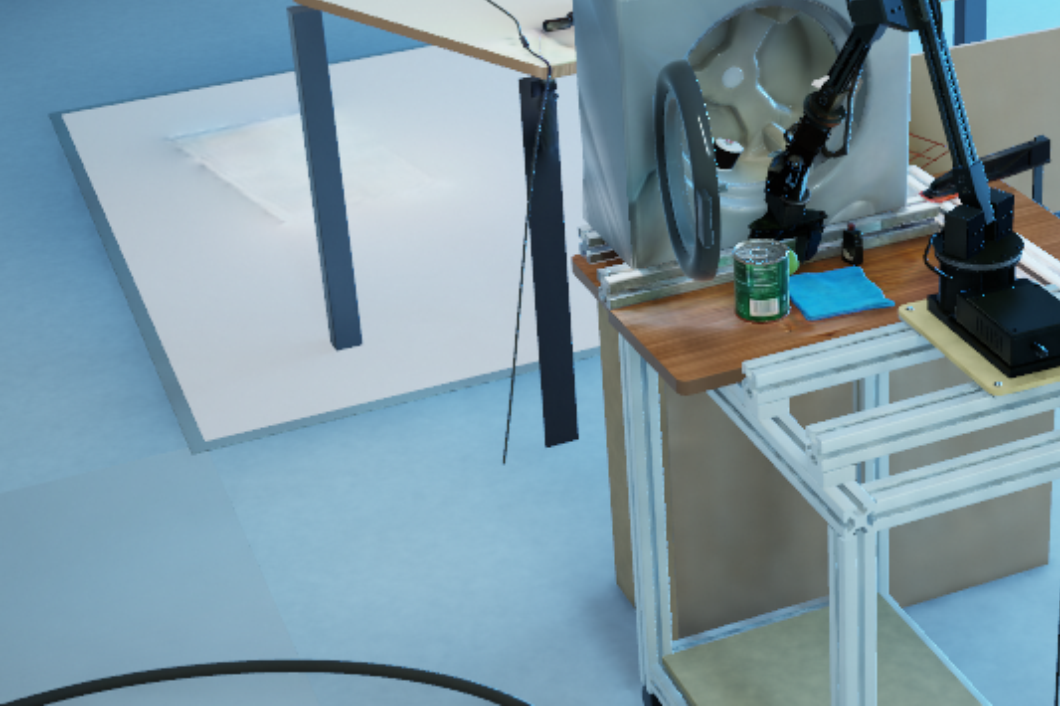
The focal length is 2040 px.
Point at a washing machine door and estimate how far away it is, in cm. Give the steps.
Location: (689, 130)
Opposite edges: (675, 60), (706, 280)
Size in pixels = √((706 - 675)² + (280 - 60)²) = 222 px
Real size ≈ 24.3 cm
Distance = focal length · real size / size in pixels = 2040 · 24.3 / 222 = 223.3 cm
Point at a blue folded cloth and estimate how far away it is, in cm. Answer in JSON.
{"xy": [814, 289], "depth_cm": 246.1}
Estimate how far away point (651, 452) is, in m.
2.69
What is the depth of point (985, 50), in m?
2.77
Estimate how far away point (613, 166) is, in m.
2.44
